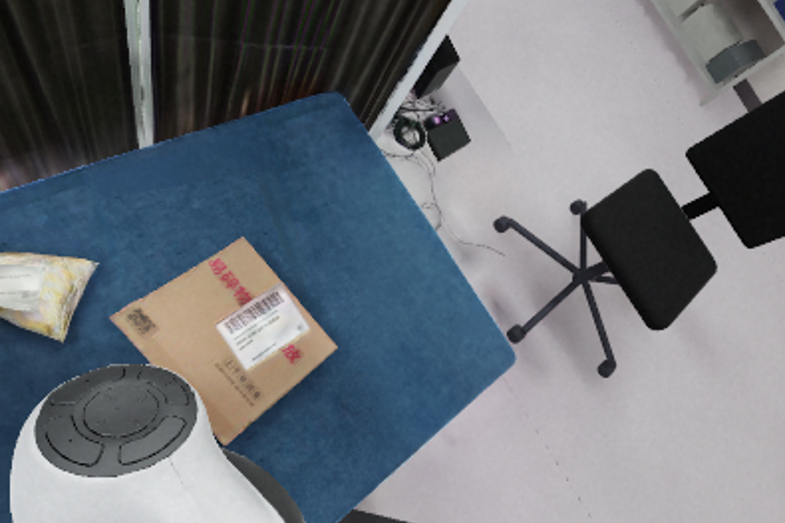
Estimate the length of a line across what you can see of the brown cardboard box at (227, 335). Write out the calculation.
Physical size ≈ 19.9 cm
Opposite edges: (177, 277), (280, 397)
Apparent size = √((280 − 177)² + (397 − 277)²) = 158 px
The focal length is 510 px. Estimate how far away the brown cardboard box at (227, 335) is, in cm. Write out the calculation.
Distance = focal length × physical size ÷ apparent size = 510 × 19.9 ÷ 158 = 64.2 cm
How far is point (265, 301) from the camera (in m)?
0.683
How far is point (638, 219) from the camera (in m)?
1.633
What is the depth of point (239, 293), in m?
0.671
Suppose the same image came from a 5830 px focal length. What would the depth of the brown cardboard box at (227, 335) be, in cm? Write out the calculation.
Distance = focal length × physical size ÷ apparent size = 5830 × 19.9 ÷ 158 = 734.3 cm
